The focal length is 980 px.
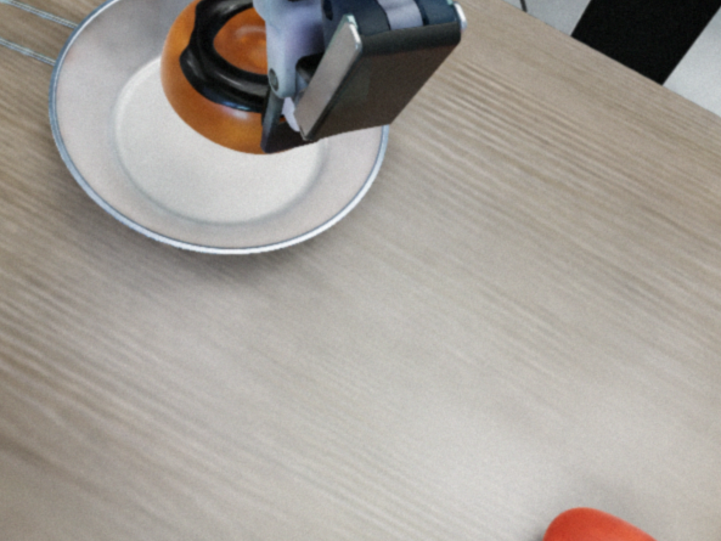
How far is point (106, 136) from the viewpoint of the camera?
1.317 ft

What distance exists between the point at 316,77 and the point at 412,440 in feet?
0.54

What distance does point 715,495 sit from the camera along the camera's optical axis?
0.39 m

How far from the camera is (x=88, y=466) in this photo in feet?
1.13

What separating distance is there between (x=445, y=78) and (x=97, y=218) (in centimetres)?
17.2

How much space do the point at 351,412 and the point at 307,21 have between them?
0.515 ft

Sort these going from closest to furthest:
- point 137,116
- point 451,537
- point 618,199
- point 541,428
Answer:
point 451,537 < point 541,428 < point 137,116 < point 618,199

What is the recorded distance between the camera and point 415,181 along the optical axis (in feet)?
1.40

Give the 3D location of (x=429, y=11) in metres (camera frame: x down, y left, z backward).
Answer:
(-0.063, -0.017, -0.240)

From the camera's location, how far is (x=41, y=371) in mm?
357

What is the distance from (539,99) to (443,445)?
6.99 inches

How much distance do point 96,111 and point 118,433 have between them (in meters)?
0.13

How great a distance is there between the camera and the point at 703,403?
405 millimetres

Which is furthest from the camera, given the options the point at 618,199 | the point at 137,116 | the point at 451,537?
the point at 618,199

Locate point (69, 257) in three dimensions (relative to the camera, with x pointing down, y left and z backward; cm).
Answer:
(-0.5, 11.2, -37.9)

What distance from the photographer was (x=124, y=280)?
1.245ft

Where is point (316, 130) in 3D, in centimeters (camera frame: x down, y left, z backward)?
(-3.9, 1.2, -27.6)

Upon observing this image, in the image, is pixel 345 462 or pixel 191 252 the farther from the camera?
pixel 191 252

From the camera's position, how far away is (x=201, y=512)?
34.6 centimetres

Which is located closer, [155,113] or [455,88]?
[155,113]

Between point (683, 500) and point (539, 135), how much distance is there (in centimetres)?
17.1

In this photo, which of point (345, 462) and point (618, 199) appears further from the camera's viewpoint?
point (618, 199)

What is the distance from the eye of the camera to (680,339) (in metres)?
0.42
